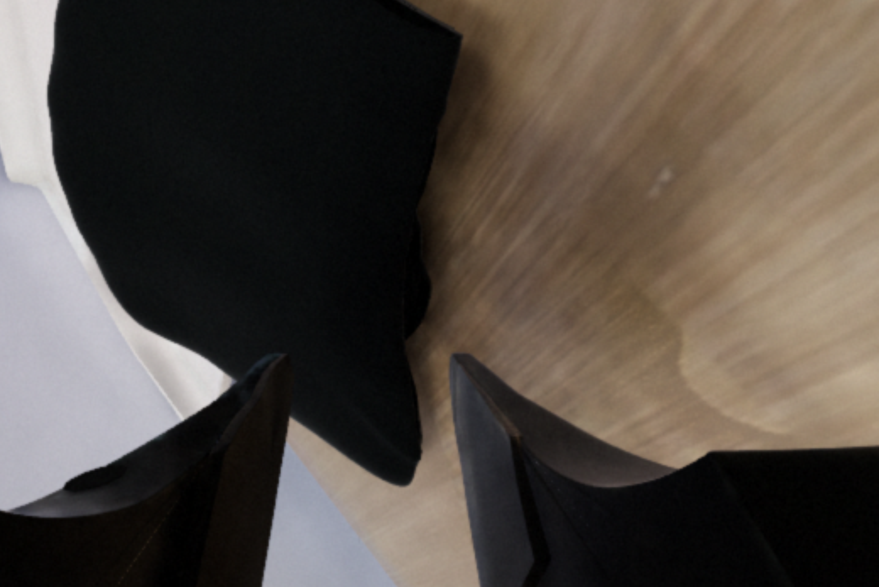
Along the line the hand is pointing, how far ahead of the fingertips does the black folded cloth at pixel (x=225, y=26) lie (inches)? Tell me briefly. 2.4 inches.
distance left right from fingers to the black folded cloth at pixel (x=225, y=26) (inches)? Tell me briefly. Maybe 1.4 inches left.
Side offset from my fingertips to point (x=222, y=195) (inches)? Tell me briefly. 2.0 inches left, roughly.
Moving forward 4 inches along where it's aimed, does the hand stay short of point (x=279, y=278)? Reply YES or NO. NO
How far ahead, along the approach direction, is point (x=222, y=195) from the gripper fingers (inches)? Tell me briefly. I'd say 2.3 inches.
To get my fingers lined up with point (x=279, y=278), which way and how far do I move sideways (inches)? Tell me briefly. Approximately 1.3 inches left.
